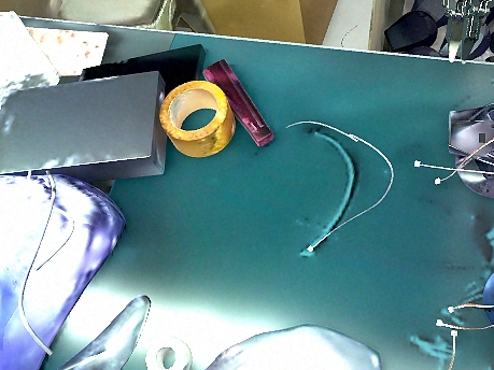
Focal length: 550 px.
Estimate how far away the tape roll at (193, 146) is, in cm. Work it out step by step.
Actual size ≈ 12.4 cm
Edges: (180, 85), (215, 153)
Apparent size = √((215 - 180)² + (153 - 85)²) = 76 px
Depth = focal length × actual size / apparent size = 550 × 12.4 / 76 = 89.7 cm
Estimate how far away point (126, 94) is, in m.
0.902
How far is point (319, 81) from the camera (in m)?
0.934
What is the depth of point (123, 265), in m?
0.836
